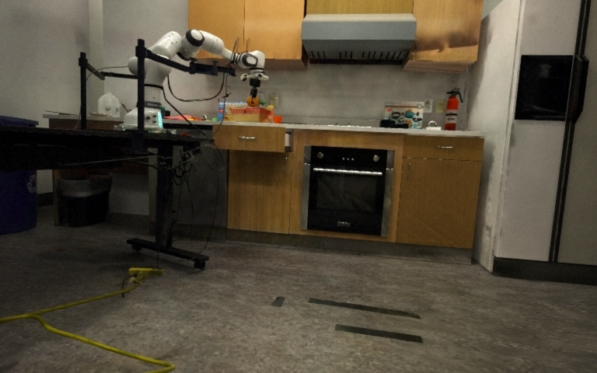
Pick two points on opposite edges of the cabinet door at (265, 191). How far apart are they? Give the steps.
Real span ≈ 45.0 cm
Endpoints: (228, 190), (290, 193)
Span in the image = √((290 − 228)² + (193 − 190)²) = 62 px
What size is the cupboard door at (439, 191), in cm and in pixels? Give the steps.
Real span ≈ 57.2 cm
Endpoints: (435, 245), (442, 159)
Span in the image = √((442 − 435)² + (245 − 159)²) = 86 px
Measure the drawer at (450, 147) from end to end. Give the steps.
Real span ≈ 49.4 cm
Endpoints: (403, 146), (483, 149)
Span in the image = √((483 − 403)² + (149 − 146)²) = 80 px
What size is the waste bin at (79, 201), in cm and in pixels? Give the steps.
Real span ≈ 43.7 cm
Endpoints: (85, 175), (92, 224)
Span in the image = √((92 − 85)² + (224 − 175)²) = 49 px
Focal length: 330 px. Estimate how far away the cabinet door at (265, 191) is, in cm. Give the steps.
Depth = focal length × real span / span in the image = 330 × 45.0 / 62 = 239.5 cm
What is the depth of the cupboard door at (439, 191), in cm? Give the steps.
Depth = focal length × real span / span in the image = 330 × 57.2 / 86 = 219.5 cm
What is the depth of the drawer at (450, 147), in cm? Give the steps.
Depth = focal length × real span / span in the image = 330 × 49.4 / 80 = 203.8 cm
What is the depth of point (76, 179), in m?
2.757
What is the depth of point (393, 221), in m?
2.253
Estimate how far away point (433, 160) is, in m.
2.173
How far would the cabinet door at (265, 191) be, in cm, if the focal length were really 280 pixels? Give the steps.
Depth = focal length × real span / span in the image = 280 × 45.0 / 62 = 203.2 cm
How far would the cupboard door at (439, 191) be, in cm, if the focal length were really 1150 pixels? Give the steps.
Depth = focal length × real span / span in the image = 1150 × 57.2 / 86 = 764.9 cm
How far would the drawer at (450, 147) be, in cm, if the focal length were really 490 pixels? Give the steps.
Depth = focal length × real span / span in the image = 490 × 49.4 / 80 = 302.6 cm
